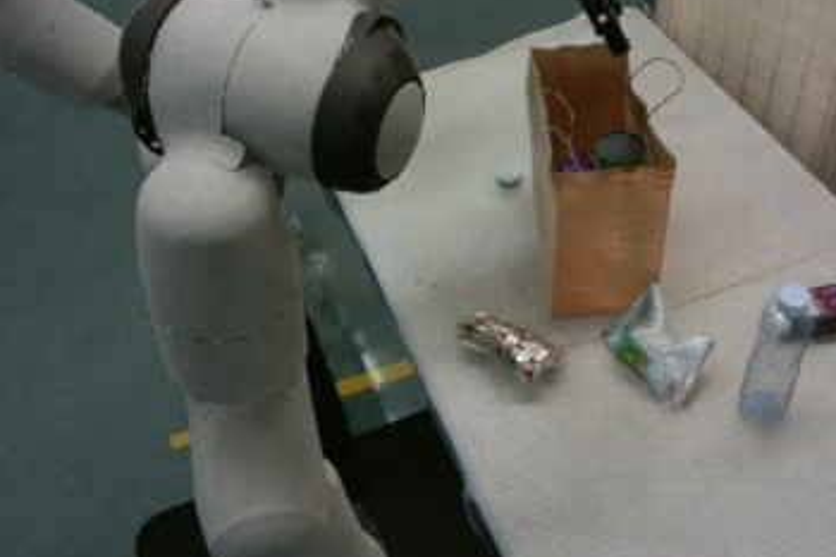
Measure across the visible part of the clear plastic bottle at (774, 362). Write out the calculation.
Actual size: about 6.3 cm
Edge pixels: (750, 354), (799, 370)
Size in pixels = sqrt((799 - 750)^2 + (370 - 354)^2) = 52 px
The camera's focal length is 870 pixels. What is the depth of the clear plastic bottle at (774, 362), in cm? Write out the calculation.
Distance from the camera = focal length * actual size / size in pixels = 870 * 6.3 / 52 = 105.4 cm
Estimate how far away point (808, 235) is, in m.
1.329
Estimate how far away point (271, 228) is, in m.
0.574
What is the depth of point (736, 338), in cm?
121.8
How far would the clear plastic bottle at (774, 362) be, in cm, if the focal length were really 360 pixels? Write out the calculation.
Distance from the camera = focal length * actual size / size in pixels = 360 * 6.3 / 52 = 43.6 cm
